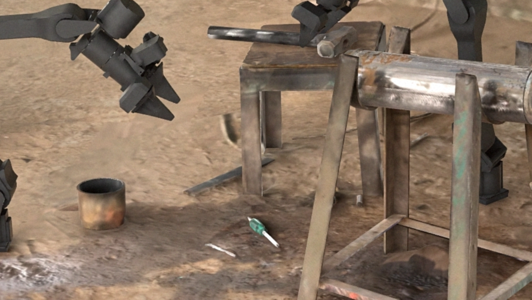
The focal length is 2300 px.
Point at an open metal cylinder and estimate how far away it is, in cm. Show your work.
Location: (109, 211)
Edge pixels: (78, 204), (125, 203)
Span in pixels = sqrt((125 - 78)^2 + (204 - 203)^2) = 47 px
True span: about 9.0 cm
Depth = focal length * true span / span in pixels = 2300 * 9.0 / 47 = 440.4 cm
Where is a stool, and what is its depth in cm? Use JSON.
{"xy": [259, 116], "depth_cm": 444.8}
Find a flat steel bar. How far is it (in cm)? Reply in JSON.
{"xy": [202, 188], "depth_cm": 453.8}
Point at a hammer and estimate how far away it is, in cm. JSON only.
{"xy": [232, 36], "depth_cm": 457.1}
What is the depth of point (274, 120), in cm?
472.0
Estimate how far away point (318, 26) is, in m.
4.373
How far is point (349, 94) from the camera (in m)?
3.793
